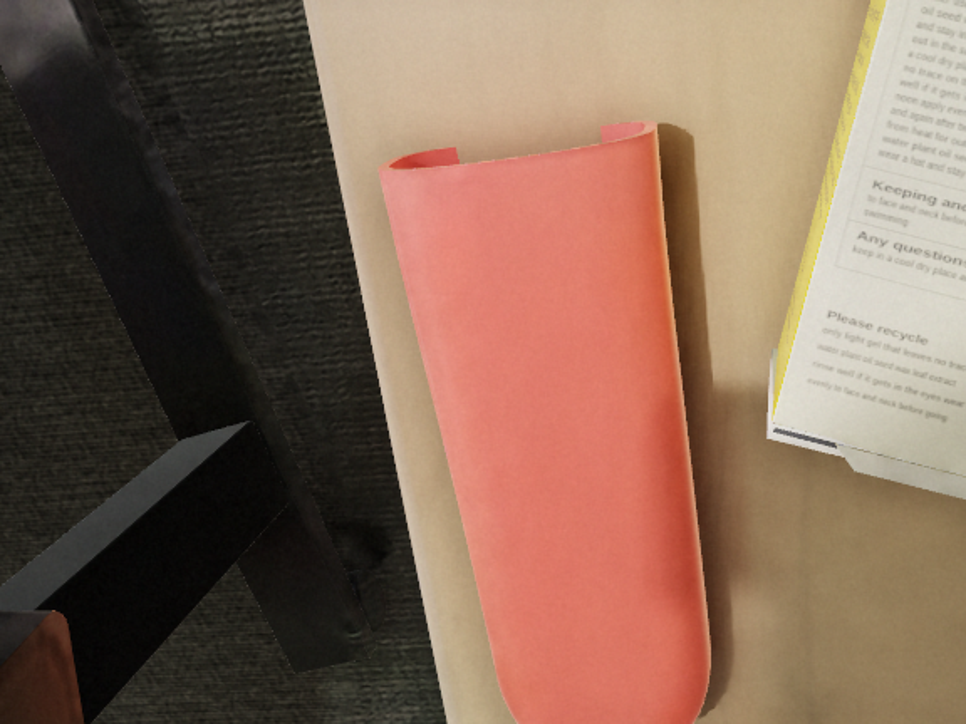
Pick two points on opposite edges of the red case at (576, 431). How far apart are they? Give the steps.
True size ≈ 3.8 cm
Edges: (444, 445), (685, 420)
Size in pixels = √((685 − 444)² + (445 − 420)²) = 242 px
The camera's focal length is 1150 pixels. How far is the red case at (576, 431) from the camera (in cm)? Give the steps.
Depth = focal length × true size / size in pixels = 1150 × 3.8 / 242 = 18.1 cm
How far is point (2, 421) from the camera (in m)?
1.093
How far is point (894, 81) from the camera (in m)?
0.139
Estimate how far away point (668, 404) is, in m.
0.176
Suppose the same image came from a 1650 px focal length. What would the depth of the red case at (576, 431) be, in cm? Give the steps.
Depth = focal length × true size / size in pixels = 1650 × 3.8 / 242 = 25.9 cm
